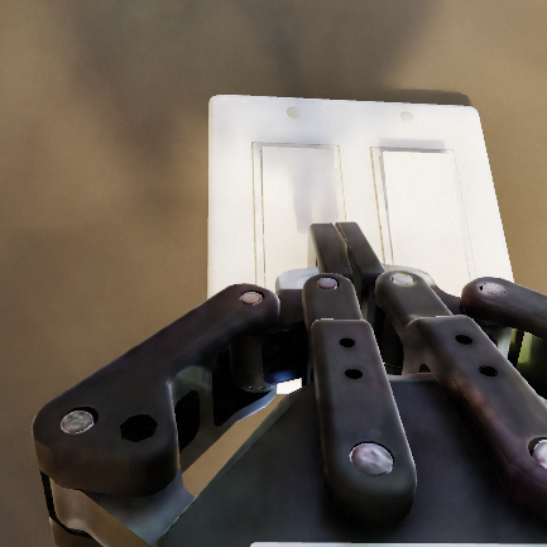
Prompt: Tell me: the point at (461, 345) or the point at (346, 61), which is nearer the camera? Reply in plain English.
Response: The point at (461, 345).

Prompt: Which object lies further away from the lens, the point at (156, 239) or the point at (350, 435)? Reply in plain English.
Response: The farther one is the point at (156, 239).

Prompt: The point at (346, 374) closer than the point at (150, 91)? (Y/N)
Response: Y.

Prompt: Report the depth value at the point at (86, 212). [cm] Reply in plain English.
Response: I'd estimate 19.0 cm.

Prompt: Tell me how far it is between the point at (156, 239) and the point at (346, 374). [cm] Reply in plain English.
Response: roughly 11.7 cm

